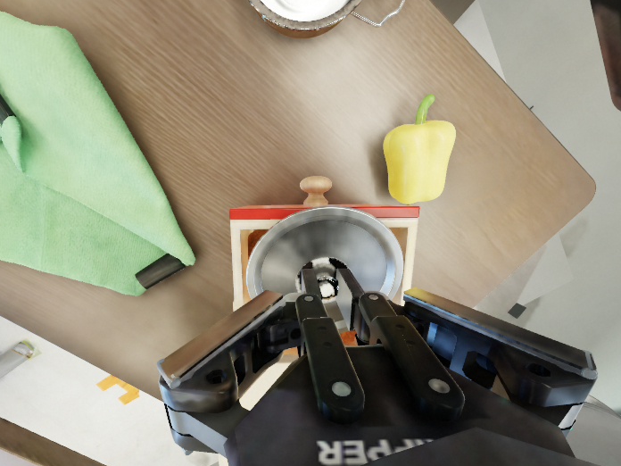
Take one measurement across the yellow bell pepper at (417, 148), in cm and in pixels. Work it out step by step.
Real span ≈ 4.9 cm
Opposite edges: (383, 140), (449, 156)
Span in pixels = sqrt((449 - 383)^2 + (156 - 140)^2) = 68 px
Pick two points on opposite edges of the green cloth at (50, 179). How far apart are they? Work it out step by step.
Real span ≈ 19.5 cm
Opposite edges: (28, 266), (84, 56)
Span in pixels = sqrt((84 - 28)^2 + (266 - 56)^2) = 217 px
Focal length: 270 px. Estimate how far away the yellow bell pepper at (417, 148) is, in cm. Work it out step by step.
Distance from the camera = focal length * real span / span in pixels = 270 * 4.9 / 68 = 19.5 cm
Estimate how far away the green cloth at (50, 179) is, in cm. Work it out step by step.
Distance from the camera = focal length * real span / span in pixels = 270 * 19.5 / 217 = 24.3 cm
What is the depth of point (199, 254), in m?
0.265
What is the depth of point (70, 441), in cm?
130.9
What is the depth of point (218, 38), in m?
0.207
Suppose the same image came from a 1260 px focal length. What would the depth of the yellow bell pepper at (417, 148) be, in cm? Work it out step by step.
Distance from the camera = focal length * real span / span in pixels = 1260 * 4.9 / 68 = 90.8 cm
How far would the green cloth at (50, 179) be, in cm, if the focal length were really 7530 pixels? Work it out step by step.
Distance from the camera = focal length * real span / span in pixels = 7530 * 19.5 / 217 = 676.7 cm
